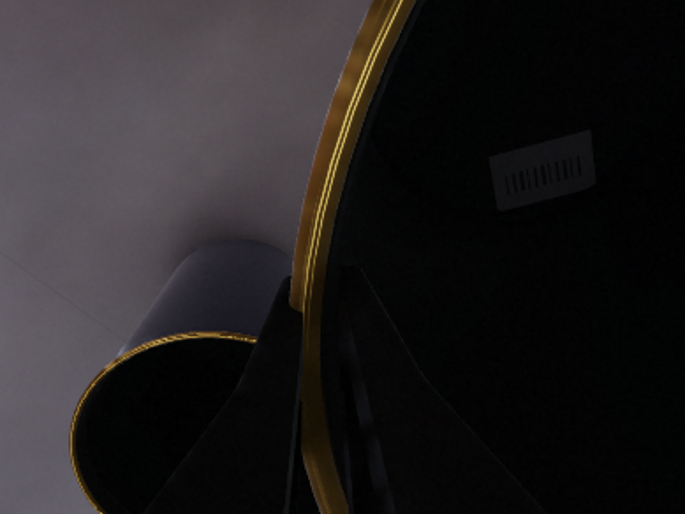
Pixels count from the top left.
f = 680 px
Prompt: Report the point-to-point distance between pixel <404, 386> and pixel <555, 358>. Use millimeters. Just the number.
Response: 222

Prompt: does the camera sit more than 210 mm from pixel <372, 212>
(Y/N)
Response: Y.

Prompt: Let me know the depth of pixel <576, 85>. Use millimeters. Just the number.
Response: 365

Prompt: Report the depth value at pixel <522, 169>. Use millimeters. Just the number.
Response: 382

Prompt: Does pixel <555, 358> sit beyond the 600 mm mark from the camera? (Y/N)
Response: N.

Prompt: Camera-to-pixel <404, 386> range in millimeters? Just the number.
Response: 83

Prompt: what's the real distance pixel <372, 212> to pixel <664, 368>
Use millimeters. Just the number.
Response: 133

